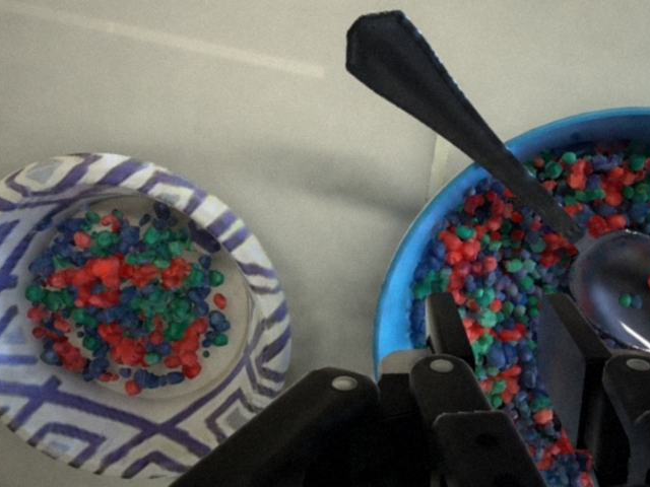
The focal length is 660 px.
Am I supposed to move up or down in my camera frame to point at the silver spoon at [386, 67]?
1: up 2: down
1
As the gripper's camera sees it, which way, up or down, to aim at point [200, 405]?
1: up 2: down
2
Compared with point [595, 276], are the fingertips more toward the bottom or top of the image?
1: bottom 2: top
1
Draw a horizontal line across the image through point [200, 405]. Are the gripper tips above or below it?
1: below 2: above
2
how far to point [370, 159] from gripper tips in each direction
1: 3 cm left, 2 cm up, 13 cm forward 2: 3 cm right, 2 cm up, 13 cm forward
1
